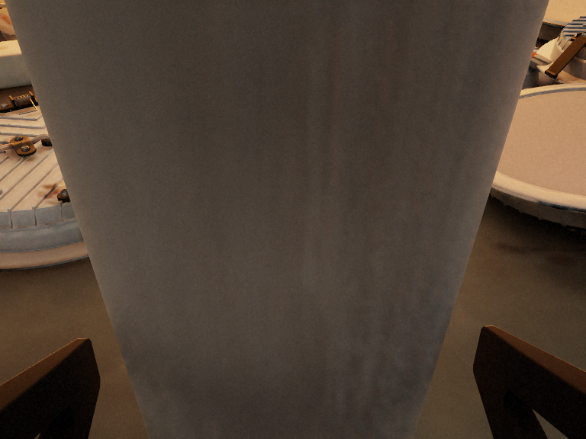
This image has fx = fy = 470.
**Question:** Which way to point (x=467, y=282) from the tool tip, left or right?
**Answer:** right

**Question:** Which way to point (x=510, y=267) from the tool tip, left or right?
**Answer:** right

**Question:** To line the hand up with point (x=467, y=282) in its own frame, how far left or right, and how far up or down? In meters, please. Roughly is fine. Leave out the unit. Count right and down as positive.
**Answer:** (0.09, 0.05)

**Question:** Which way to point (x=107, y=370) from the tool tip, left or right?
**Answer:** left

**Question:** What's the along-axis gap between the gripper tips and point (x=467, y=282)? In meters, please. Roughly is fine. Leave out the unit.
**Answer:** 0.10

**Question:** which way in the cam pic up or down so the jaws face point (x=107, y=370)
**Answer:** down

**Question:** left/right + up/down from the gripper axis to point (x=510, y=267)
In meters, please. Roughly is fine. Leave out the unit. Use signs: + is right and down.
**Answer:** (0.11, 0.05)

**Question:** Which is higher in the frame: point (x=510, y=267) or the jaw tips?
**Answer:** point (x=510, y=267)

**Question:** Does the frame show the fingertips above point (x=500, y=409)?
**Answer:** yes

